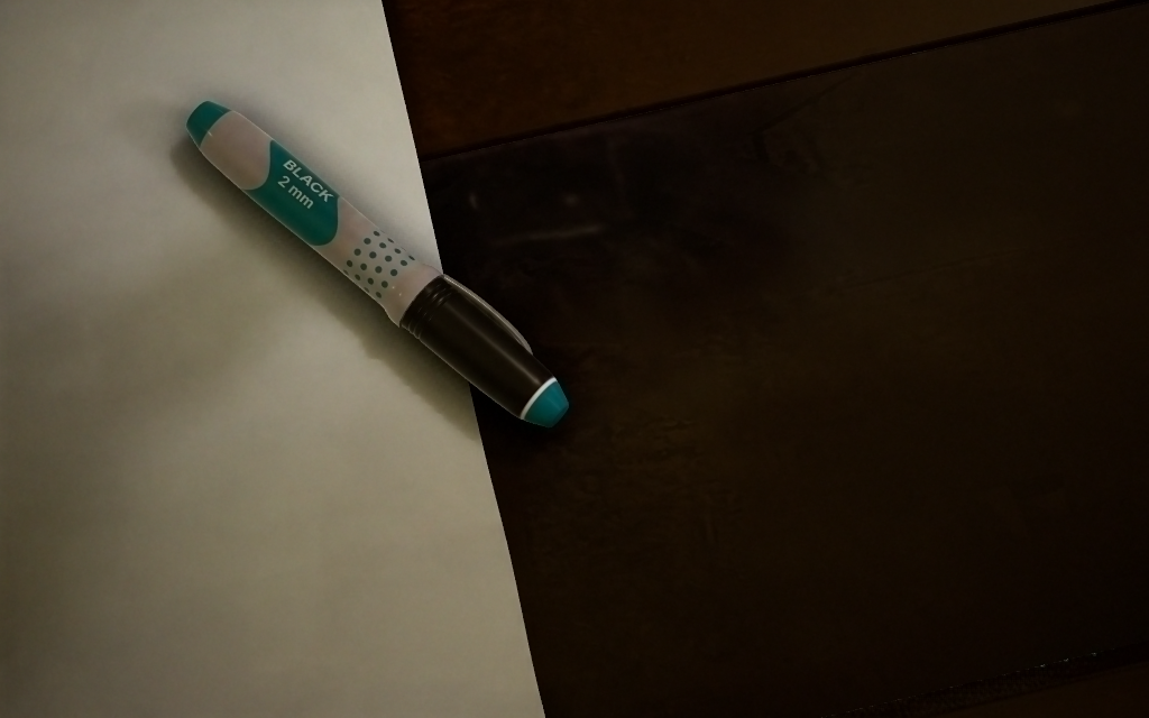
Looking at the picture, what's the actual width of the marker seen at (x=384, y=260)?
0.7 inches
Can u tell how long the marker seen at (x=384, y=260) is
3.4 inches
